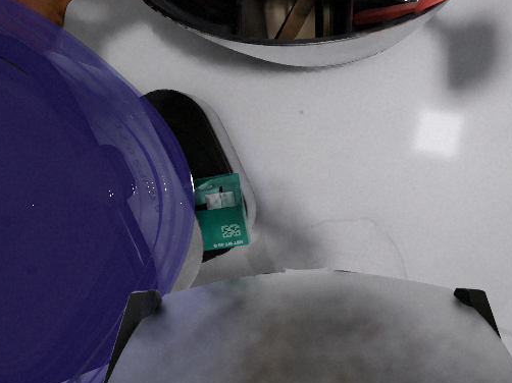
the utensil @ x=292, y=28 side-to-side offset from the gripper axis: left by 0.5 centimetres
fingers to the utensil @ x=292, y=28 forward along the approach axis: 29.7 centimetres
